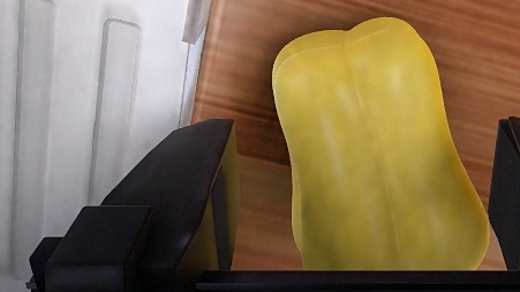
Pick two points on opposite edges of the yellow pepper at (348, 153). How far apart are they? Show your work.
True size ≈ 3.5 cm
Edge pixels: (290, 162), (453, 139)
Size in the image = √((453 - 290)² + (162 - 139)²) = 165 px
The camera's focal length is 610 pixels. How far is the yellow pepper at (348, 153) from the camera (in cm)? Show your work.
Depth = focal length × true size / size in the image = 610 × 3.5 / 165 = 12.9 cm
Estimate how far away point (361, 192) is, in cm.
12.6
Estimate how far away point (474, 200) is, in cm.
13.5
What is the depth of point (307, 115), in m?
0.122
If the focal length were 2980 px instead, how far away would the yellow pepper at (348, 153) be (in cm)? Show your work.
Depth = focal length × true size / size in the image = 2980 × 3.5 / 165 = 63.2 cm
